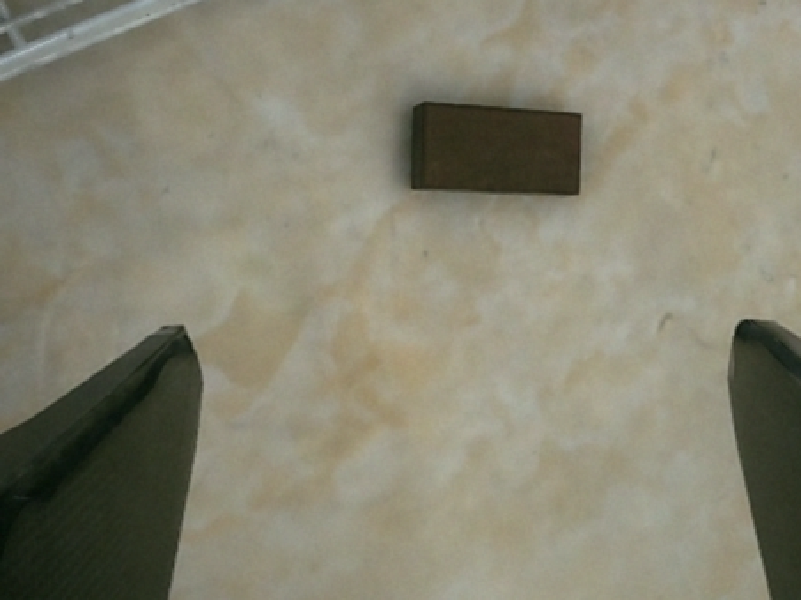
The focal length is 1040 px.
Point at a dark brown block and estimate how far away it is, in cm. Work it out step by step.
Location: (507, 167)
Edge pixels: (411, 145), (581, 153)
Apparent span = sqrt((581 - 411)^2 + (153 - 145)^2) = 170 px
Real span: about 6.1 cm
Depth = focal length * real span / apparent span = 1040 * 6.1 / 170 = 37.3 cm
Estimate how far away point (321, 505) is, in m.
0.364
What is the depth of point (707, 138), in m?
0.409
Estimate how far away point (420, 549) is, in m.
0.375
